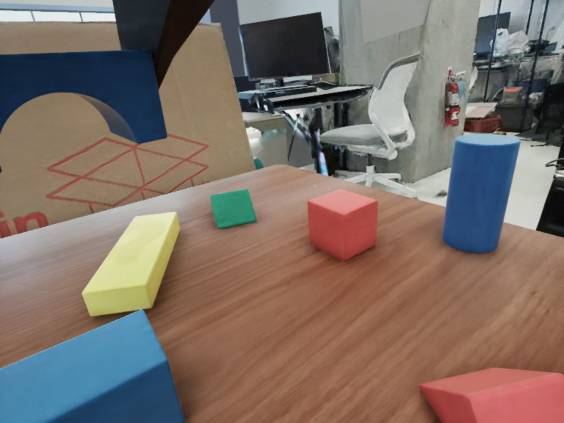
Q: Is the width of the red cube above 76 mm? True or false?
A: False
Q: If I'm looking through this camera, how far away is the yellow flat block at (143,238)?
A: 198 mm.
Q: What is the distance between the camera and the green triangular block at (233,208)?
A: I'd say 243 mm.
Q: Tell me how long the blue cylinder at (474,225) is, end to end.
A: It measures roughly 65 mm.
